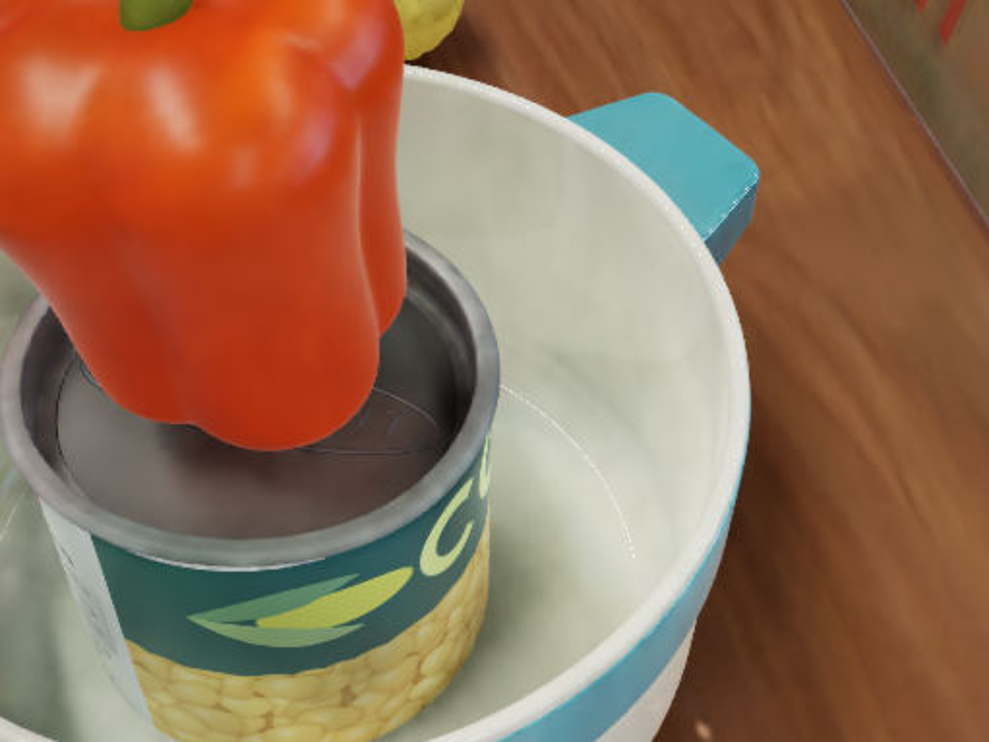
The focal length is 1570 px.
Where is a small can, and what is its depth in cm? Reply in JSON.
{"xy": [169, 630], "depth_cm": 20.6}
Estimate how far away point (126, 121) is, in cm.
15.3
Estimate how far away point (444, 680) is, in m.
0.242
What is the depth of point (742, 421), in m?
0.206
